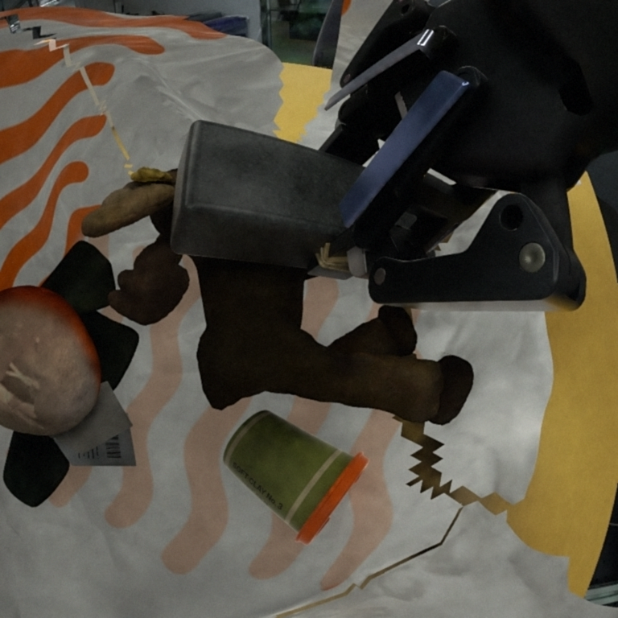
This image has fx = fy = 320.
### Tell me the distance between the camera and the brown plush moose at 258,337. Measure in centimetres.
Approx. 13.1 cm.

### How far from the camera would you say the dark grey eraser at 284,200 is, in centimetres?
Approx. 11.2 cm.

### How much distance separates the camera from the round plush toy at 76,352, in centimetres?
Approx. 11.8 cm.

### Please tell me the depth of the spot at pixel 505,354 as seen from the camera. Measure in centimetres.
Approx. 13.8 cm.

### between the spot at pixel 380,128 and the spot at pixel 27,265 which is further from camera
The spot at pixel 27,265.

